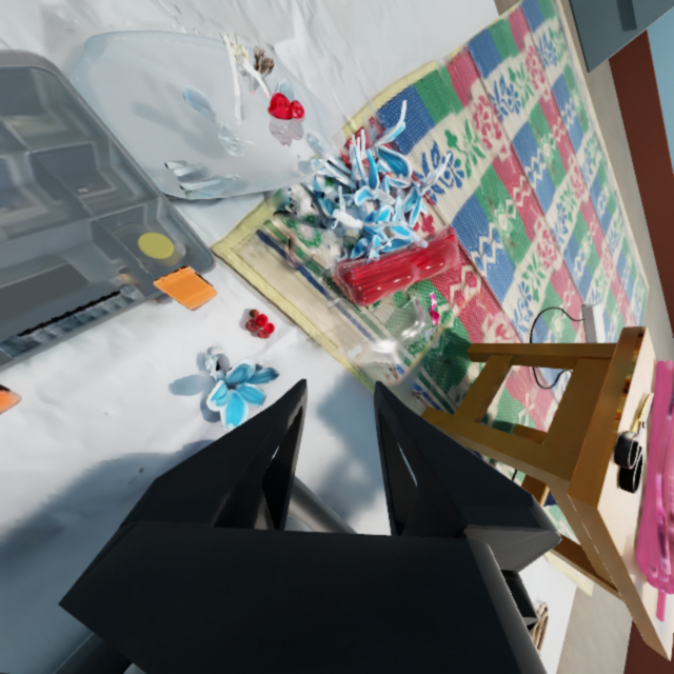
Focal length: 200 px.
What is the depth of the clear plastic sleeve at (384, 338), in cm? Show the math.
Real size ~ 12.5 cm
Edges: (383, 304), (386, 366)
Size in pixels = sqrt((386 - 383)**2 + (366 - 304)**2) = 62 px
Distance = focal length * real size / size in pixels = 200 * 12.5 / 62 = 40.3 cm
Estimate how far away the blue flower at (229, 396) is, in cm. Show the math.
Real size ~ 8.5 cm
Edges: (221, 419), (244, 359)
Size in pixels = sqrt((244 - 221)**2 + (419 - 359)**2) = 64 px
Distance = focal length * real size / size in pixels = 200 * 8.5 / 64 = 26.6 cm
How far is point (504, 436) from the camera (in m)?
0.317
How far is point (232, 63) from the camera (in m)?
0.215
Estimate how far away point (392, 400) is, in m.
0.088
